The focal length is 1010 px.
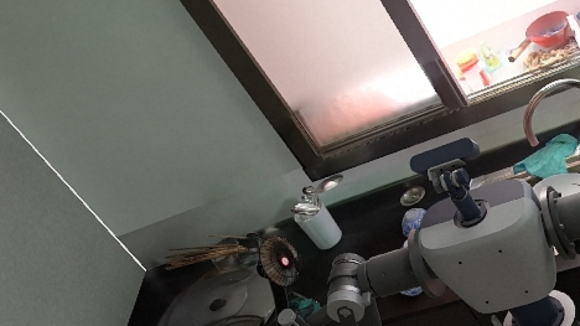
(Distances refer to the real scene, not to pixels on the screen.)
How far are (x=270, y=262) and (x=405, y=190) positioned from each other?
2.102 ft

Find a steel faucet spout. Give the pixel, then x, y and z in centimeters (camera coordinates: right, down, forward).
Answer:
(542, 94), at (69.9, -18.8, 285.6)

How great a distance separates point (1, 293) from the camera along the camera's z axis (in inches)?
129.27

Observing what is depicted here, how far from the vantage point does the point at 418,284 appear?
2.477m

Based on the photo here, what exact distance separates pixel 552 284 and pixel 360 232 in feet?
3.672

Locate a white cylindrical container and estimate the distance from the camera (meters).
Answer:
(315, 226), 3.393 meters

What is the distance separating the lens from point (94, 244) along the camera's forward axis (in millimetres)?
3786

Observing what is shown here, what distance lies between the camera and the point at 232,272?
362.1 centimetres

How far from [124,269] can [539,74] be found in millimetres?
1733

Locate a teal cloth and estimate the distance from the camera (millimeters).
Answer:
(549, 164), 3149 millimeters

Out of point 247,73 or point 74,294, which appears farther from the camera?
point 74,294

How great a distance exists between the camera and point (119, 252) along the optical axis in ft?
12.803

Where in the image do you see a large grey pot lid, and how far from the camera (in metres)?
[201,315], 3.511 metres

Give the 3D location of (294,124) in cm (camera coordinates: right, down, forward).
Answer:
(1.4, -12.6, 335.0)

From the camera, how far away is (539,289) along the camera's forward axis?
2.372m

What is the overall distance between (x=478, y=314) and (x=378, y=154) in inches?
25.63

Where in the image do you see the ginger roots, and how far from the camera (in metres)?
(559, 53), 3.147 metres

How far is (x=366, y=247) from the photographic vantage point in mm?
3358

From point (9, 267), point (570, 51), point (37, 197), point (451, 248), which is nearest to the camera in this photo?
point (451, 248)

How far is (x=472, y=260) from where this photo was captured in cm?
233.3

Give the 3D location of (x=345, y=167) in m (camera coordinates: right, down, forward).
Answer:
(0.186, 0.017, 3.443)

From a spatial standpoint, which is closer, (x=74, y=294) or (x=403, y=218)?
(x=403, y=218)
